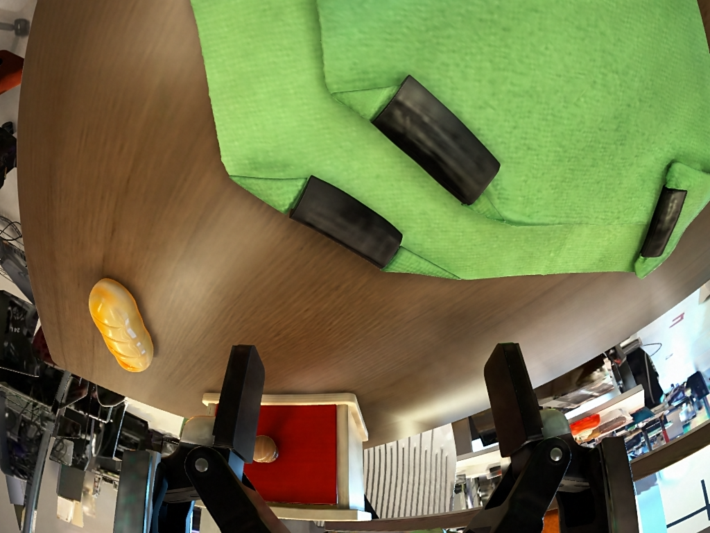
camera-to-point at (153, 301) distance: 0.176m
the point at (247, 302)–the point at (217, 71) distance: 0.122m
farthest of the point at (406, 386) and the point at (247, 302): the point at (406, 386)
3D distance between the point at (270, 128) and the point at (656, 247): 0.205m
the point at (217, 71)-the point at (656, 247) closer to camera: the point at (217, 71)
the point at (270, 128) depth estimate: 0.102m
